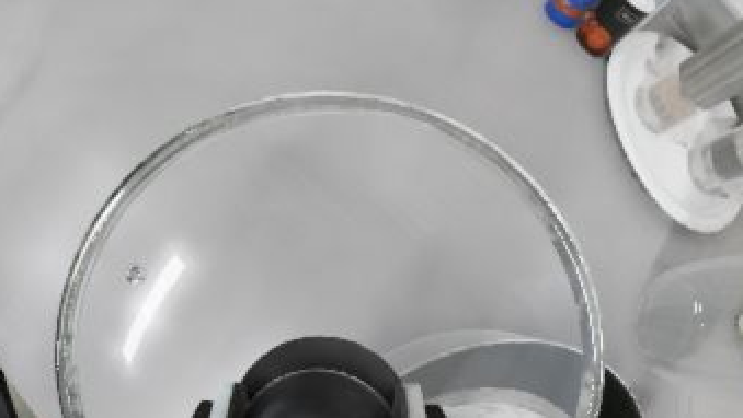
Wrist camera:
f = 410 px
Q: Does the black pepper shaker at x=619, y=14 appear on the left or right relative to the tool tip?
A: To line up with the black pepper shaker at x=619, y=14, the gripper must shift right.
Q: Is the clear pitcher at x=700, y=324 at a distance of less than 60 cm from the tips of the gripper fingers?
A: yes
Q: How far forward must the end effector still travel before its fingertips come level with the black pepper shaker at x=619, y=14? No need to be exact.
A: Moving straight along its axis, the tool tip reaches the level of the black pepper shaker at x=619, y=14 after 25 cm.
